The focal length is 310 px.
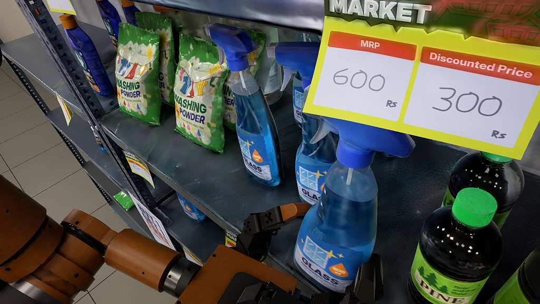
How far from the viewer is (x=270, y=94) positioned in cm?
76.2

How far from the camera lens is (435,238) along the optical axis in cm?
30.0

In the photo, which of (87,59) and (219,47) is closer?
(219,47)

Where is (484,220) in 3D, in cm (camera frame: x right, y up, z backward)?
(18.3, -5.8, -26.7)

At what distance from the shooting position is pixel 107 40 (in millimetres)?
1342

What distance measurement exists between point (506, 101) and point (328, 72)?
0.08 metres

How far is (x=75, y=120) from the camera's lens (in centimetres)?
165.7

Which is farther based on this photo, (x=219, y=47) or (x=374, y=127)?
(x=219, y=47)

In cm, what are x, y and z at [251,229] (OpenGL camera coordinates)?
(-2.4, -10.4, -41.9)

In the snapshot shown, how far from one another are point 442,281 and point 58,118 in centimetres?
193.6

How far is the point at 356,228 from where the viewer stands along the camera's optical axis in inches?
11.94

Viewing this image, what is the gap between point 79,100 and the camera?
812mm

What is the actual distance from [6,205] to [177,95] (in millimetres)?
395

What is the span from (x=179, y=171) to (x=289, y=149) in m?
0.23

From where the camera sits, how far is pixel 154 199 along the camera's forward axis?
109.4cm

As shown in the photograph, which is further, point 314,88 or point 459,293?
point 459,293

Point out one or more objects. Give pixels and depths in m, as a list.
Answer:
- washing powder bag (193,76): 0.638 m
- green detergent bag (132,92): 0.751 m
- spray bottle (322,230): 0.332 m

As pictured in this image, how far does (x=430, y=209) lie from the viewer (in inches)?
19.49
